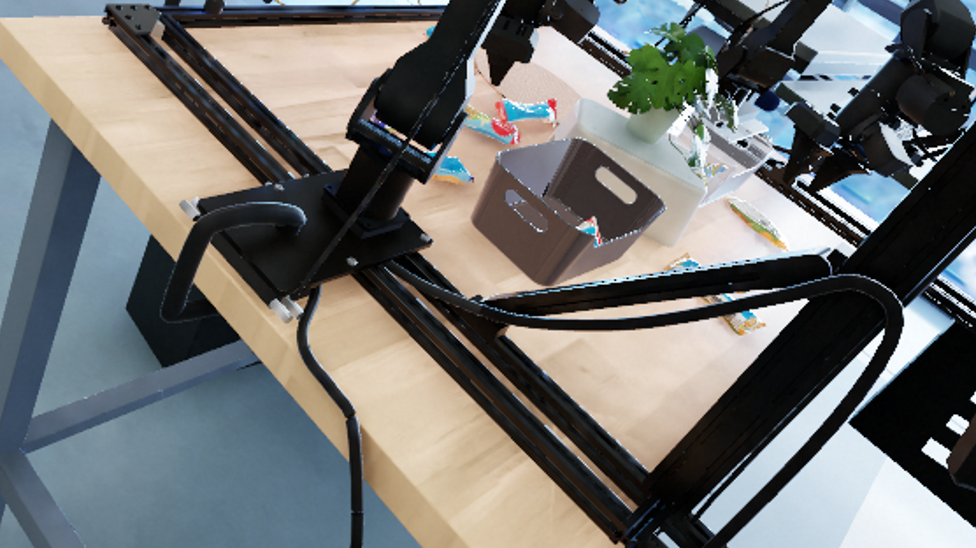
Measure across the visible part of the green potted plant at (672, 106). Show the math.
Real size ≈ 13.6 cm
Edges: (648, 143), (712, 49)
Size in the image = sqrt((712 - 648)^2 + (143 - 49)^2) = 114 px
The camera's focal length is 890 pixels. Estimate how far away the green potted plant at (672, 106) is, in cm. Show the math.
Depth = focal length * real size / size in the image = 890 * 13.6 / 114 = 106.2 cm
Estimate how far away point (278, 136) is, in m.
0.909
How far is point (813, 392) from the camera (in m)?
0.613
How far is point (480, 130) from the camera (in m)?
1.139
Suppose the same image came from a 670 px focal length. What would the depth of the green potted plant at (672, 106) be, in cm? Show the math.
Depth = focal length * real size / size in the image = 670 * 13.6 / 114 = 79.9 cm
